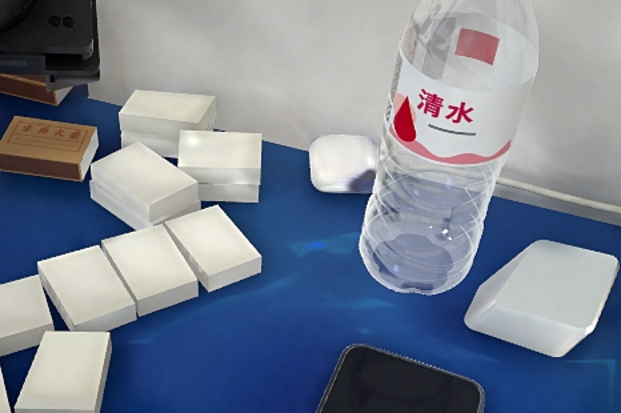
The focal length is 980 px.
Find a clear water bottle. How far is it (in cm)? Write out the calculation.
Location: (427, 127)
Endpoints: (385, 112), (514, 138)
Span in pixels = √((514 − 385)² + (138 − 112)²) = 132 px
True span ≈ 6.6 cm
Depth = focal length × true span / span in pixels = 980 × 6.6 / 132 = 49.0 cm
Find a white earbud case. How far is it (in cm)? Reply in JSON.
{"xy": [337, 155], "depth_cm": 61.5}
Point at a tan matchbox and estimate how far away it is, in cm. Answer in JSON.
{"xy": [57, 155], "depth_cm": 58.1}
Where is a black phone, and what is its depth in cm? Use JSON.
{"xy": [376, 407], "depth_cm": 49.2}
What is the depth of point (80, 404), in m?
0.465
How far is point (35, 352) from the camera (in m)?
0.498
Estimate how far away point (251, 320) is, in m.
0.534
